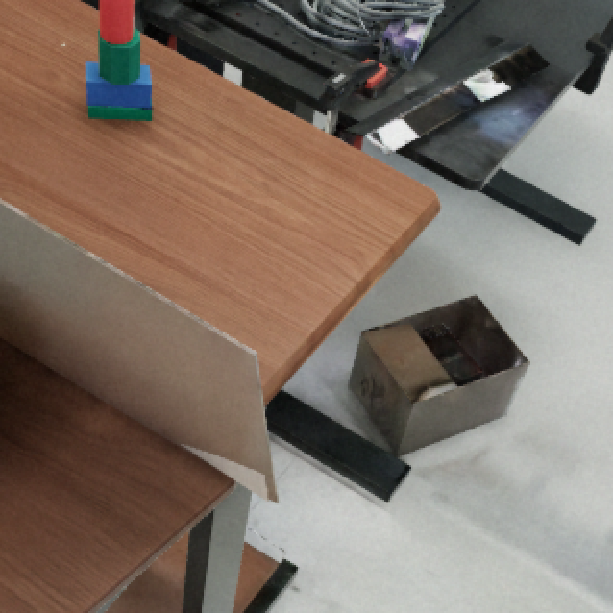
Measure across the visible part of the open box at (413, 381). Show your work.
Actual size: about 27.9 cm
Endpoints: (357, 403), (514, 342)
Size in pixels = sqrt((514 - 357)^2 + (403 - 342)^2) = 168 px
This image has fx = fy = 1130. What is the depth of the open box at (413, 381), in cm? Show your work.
Distance = focal length * actual size / size in pixels = 1130 * 27.9 / 168 = 187.7 cm
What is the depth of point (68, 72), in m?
1.124
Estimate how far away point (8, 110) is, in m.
1.073
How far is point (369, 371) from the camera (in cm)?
183.3
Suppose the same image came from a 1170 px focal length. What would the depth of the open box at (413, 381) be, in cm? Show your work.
Distance = focal length * actual size / size in pixels = 1170 * 27.9 / 168 = 194.3 cm
